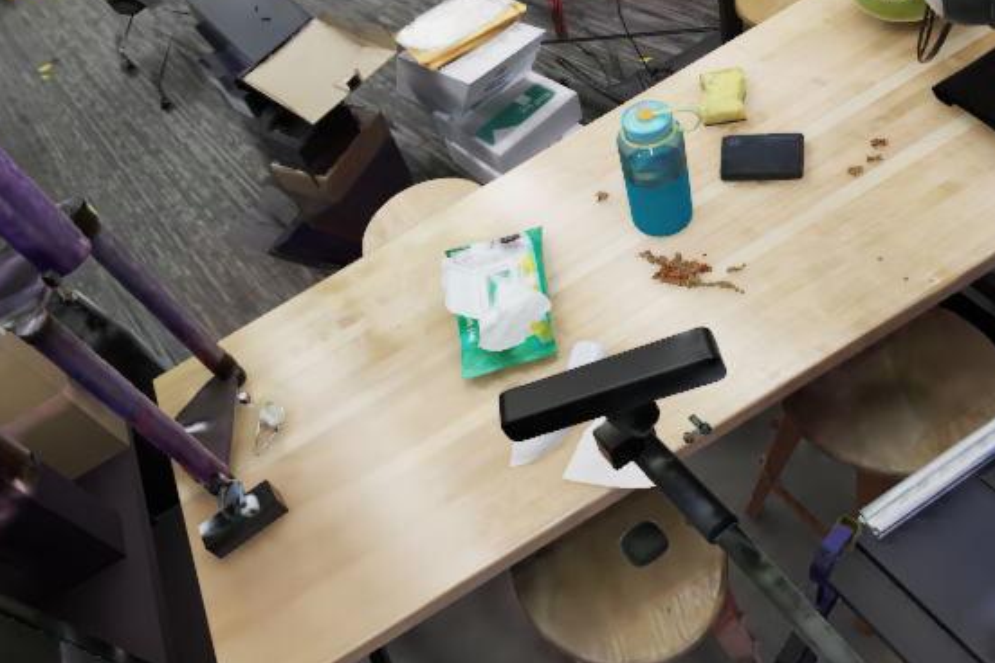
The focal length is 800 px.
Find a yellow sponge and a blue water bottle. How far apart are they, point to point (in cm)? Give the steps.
Yellow sponge: pixel (729, 108), depth ≈ 130.7 cm
Blue water bottle: pixel (646, 173), depth ≈ 112.2 cm
Difference across the image ≈ 22.7 cm
Depth difference = 130.7 − 112.2 = 18.5 cm
Distance = √(difference across the image² + depth difference²) = √(22.7² + 18.5²) = 29.3 cm
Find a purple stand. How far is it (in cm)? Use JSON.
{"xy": [22, 215], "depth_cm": 84.7}
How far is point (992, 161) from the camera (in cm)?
111.7
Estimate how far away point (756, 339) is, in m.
1.065
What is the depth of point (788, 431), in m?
1.469
